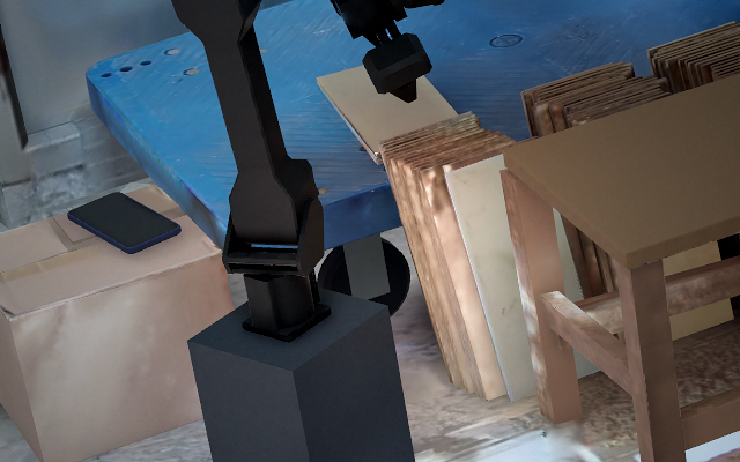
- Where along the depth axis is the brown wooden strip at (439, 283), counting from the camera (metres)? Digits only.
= 2.9
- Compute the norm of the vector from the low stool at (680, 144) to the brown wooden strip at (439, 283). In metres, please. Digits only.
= 0.4
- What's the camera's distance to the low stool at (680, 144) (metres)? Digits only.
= 2.7
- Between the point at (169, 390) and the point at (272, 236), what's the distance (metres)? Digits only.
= 0.3
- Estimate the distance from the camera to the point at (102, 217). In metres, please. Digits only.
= 3.0
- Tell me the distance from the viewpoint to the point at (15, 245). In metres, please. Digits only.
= 3.0
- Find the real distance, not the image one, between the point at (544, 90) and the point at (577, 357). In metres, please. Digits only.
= 0.3
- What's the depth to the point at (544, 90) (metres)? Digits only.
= 3.0
